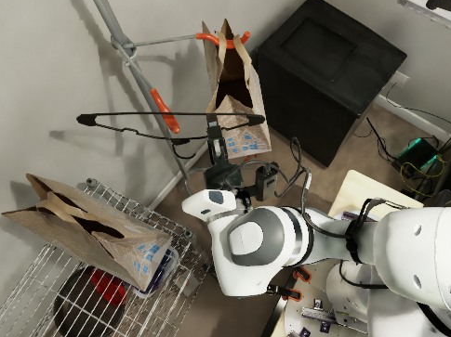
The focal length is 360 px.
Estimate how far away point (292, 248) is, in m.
0.543
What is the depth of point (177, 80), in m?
1.531
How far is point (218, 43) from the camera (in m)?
0.890
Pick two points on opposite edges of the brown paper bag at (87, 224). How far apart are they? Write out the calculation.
Physical size ≈ 17.2 cm
Endpoints: (72, 256), (99, 200)
Apparent size = √((99 - 72)² + (256 - 200)²) = 62 px
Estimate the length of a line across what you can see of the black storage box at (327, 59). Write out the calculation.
Physical size ≈ 81.1 cm
Endpoints: (276, 130), (356, 20)
Apparent size = √((356 - 276)² + (130 - 20)²) = 136 px
